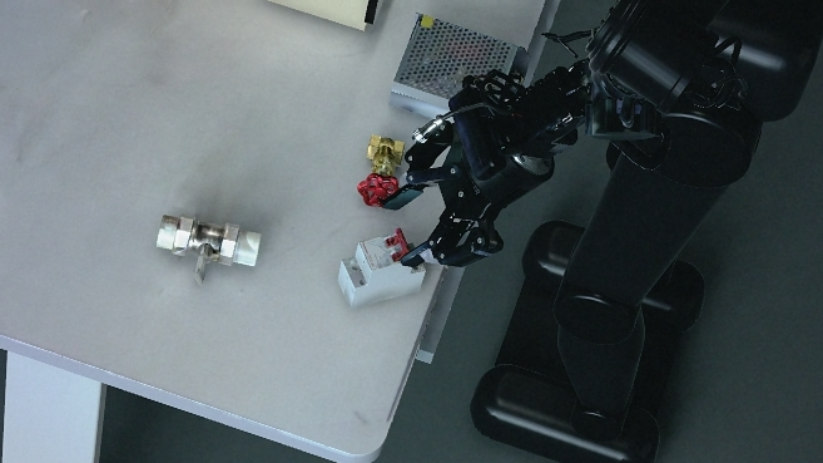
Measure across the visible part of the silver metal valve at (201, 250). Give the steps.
Actual size ≈ 9.7 cm
Edges: (156, 241), (255, 262)
Size in pixels = √((255 − 156)² + (262 − 241)²) = 101 px
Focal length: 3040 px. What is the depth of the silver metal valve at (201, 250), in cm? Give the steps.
Distance = focal length × actual size / size in pixels = 3040 × 9.7 / 101 = 292.0 cm
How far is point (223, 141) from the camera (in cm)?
303.7
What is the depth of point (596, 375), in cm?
356.5
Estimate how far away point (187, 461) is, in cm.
368.3
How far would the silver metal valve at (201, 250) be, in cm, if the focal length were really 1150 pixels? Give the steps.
Distance = focal length × actual size / size in pixels = 1150 × 9.7 / 101 = 110.4 cm
